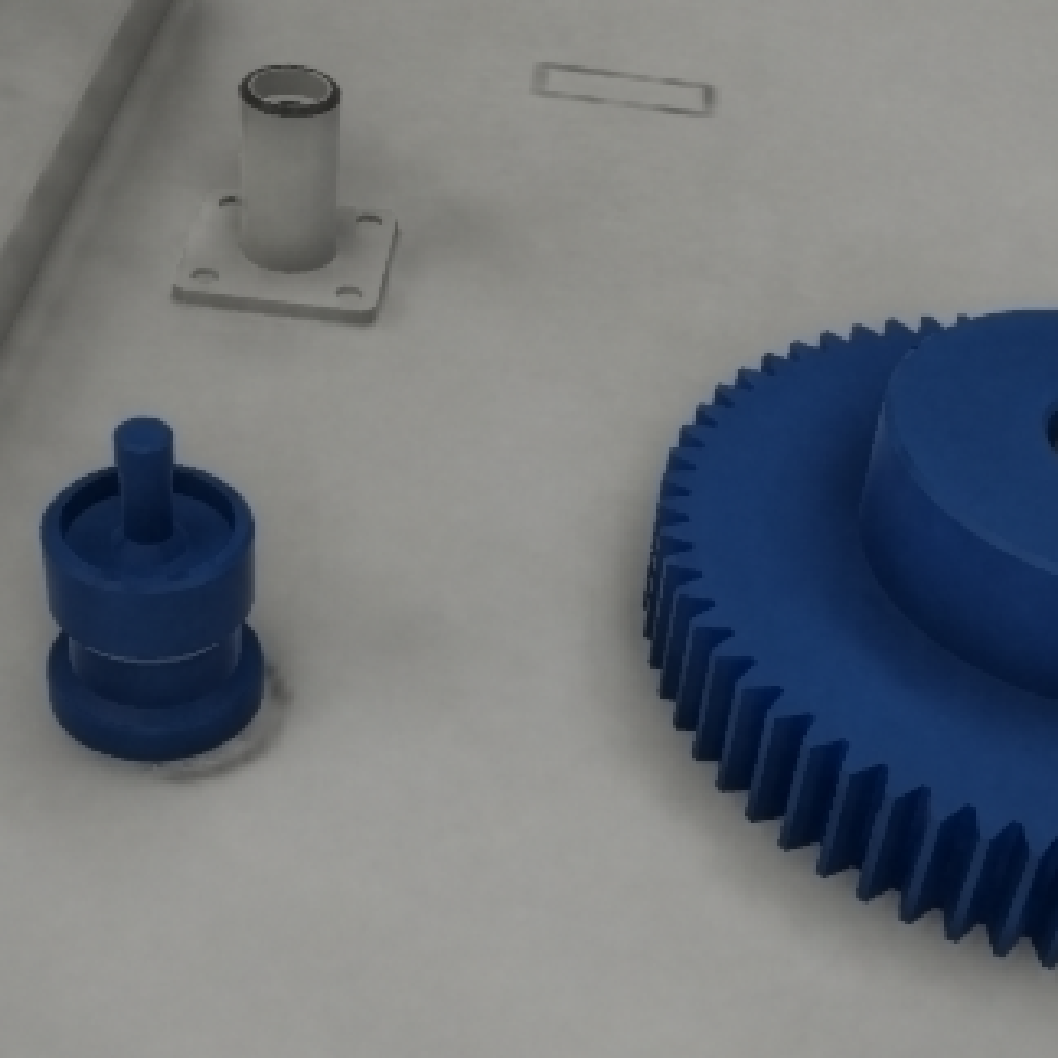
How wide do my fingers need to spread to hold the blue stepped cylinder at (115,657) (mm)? 13
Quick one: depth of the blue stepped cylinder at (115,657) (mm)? 132
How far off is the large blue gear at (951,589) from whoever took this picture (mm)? 138
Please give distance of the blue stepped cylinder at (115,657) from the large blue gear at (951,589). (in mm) 55
